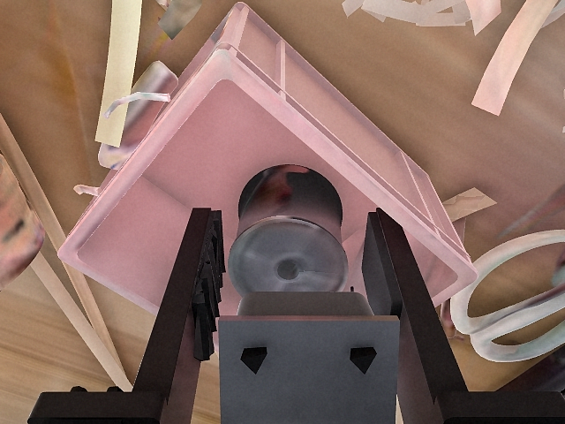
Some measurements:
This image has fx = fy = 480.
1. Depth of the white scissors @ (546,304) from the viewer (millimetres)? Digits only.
241
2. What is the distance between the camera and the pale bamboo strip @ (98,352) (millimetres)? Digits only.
265
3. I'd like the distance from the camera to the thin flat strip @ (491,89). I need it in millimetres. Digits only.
154
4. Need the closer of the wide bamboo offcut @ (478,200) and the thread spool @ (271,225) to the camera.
thread spool
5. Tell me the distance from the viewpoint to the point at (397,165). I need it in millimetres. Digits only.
191
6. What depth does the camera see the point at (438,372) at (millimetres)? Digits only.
113
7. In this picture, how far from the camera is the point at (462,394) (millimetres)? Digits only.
103
